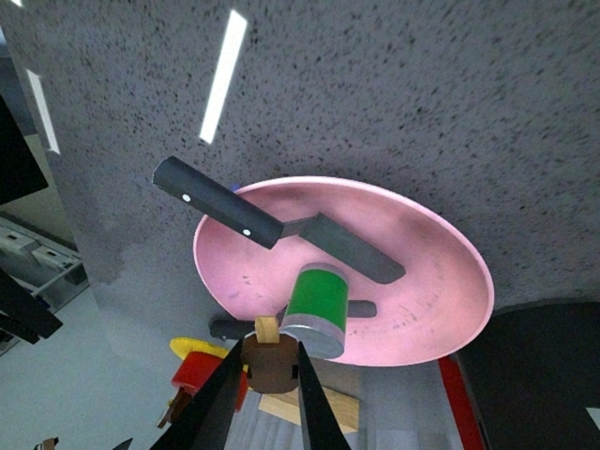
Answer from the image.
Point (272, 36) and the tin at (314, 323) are 16.3 cm apart.
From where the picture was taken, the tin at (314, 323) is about 13.2 cm away.
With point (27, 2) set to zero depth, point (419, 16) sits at -3.4 cm.
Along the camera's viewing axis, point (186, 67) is 11.7 cm out.
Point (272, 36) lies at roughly 9.8 cm from the camera.
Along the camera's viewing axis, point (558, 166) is 10.1 cm out.
